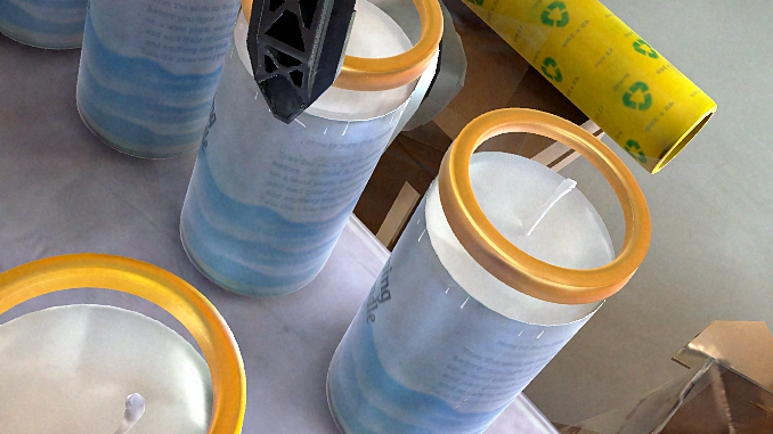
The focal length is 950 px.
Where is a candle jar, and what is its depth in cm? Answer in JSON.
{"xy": [517, 343], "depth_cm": 29.4}
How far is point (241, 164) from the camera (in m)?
0.341
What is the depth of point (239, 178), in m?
0.345
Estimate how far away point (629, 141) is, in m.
0.936
